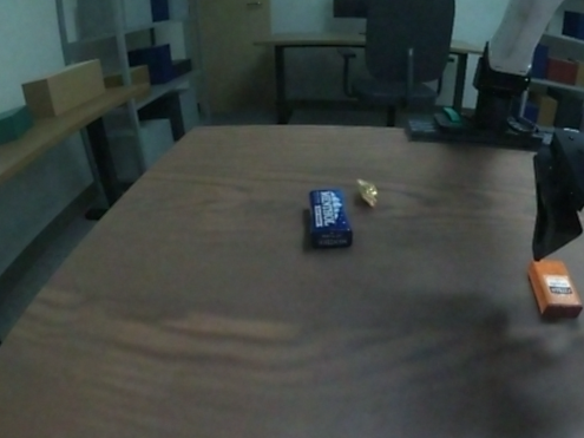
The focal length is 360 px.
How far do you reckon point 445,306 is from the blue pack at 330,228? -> Around 126 millimeters
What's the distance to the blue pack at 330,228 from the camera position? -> Around 330 millimeters
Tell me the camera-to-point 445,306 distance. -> Around 268 millimeters
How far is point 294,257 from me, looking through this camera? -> Around 334 millimeters
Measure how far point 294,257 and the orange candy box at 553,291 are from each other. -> Around 241 millimeters
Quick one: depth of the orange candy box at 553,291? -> Around 244 millimeters
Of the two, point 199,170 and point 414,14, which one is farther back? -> Point 414,14
